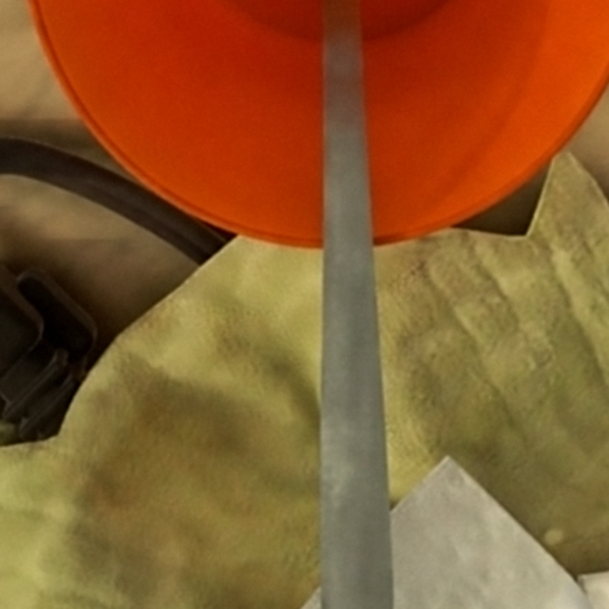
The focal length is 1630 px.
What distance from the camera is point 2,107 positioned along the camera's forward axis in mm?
295

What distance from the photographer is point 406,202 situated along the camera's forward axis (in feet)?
0.726

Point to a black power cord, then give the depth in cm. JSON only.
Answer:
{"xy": [26, 163], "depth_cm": 28.5}

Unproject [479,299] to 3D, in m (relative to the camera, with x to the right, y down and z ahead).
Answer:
(0.029, -0.001, 0.273)

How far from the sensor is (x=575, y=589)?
0.872ft

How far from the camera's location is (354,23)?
22.4cm

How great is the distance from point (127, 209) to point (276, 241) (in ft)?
0.272

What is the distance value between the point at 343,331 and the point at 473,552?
73 mm

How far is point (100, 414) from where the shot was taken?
0.902ft

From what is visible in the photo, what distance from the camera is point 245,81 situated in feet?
0.853

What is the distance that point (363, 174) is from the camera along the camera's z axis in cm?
21.4

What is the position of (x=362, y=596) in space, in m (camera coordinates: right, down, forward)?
(0.007, 0.034, 0.187)

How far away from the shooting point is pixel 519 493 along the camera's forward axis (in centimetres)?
28.6
